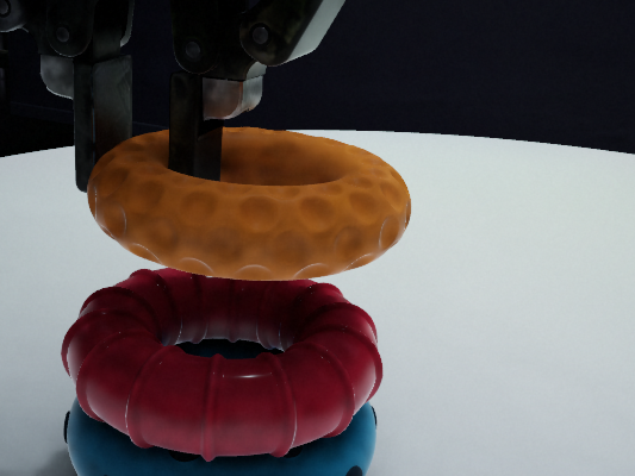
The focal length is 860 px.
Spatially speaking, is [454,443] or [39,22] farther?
[454,443]

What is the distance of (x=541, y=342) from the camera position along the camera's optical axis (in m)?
0.383

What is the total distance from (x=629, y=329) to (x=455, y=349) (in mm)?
95

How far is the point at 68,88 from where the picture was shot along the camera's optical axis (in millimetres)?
239

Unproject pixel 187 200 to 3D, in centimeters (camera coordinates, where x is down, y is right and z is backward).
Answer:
(-0.9, -3.1, -20.2)

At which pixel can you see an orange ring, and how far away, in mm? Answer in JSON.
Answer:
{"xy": [321, 190], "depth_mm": 213}

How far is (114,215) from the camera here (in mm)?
212

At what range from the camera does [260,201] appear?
202mm

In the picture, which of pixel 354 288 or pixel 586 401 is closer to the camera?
pixel 586 401

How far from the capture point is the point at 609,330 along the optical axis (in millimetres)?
401

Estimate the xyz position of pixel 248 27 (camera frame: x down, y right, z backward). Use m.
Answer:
(-0.052, -0.017, -0.213)

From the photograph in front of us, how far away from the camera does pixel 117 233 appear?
21.2cm

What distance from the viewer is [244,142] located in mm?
261

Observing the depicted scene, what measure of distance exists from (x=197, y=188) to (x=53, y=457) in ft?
0.398

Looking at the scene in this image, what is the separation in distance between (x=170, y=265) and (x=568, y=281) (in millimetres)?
301

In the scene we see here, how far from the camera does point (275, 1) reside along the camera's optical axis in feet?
0.685

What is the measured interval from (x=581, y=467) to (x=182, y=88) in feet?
0.608

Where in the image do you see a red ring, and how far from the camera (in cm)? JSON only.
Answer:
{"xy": [138, 313], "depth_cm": 25.8}

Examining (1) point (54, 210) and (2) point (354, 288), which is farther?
(1) point (54, 210)
